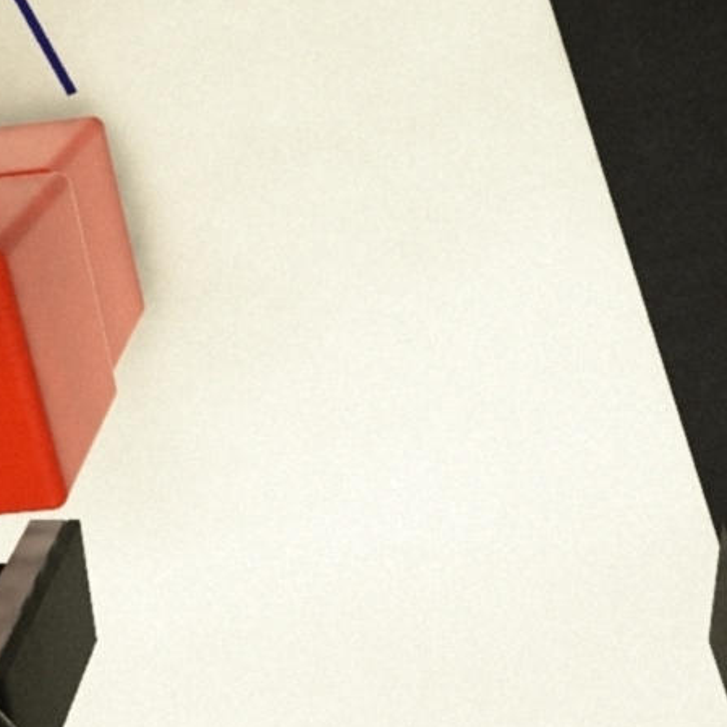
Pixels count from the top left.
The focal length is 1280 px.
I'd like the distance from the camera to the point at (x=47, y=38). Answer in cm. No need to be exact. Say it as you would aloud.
twenty-nine centimetres
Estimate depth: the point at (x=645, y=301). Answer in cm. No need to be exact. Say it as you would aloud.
thirty-one centimetres
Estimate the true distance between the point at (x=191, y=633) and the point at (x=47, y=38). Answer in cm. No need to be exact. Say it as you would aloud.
sixteen centimetres
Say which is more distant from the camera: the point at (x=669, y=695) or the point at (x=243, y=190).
the point at (x=669, y=695)
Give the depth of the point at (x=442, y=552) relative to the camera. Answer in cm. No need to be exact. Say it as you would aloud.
thirty-five centimetres
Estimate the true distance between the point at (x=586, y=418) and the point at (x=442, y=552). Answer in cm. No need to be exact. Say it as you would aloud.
five centimetres
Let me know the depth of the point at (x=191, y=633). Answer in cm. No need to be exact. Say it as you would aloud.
thirty-six centimetres
